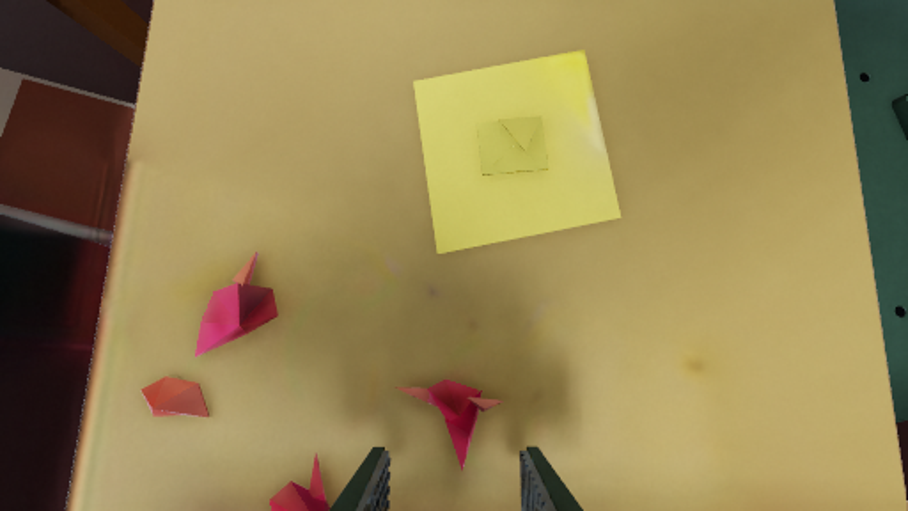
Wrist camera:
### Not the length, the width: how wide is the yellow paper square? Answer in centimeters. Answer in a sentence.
For the yellow paper square, the width is 10.0 cm.

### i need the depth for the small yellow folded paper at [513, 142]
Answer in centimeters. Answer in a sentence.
In camera coordinates, the small yellow folded paper at [513, 142] has a depth of 17.3 cm.

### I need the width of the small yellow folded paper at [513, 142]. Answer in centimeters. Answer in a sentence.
The estimated width of the small yellow folded paper at [513, 142] is 3.6 cm.

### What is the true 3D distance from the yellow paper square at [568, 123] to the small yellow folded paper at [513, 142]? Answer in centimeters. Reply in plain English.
Straight-line distance, the yellow paper square at [568, 123] to the small yellow folded paper at [513, 142]: 3.4 cm.

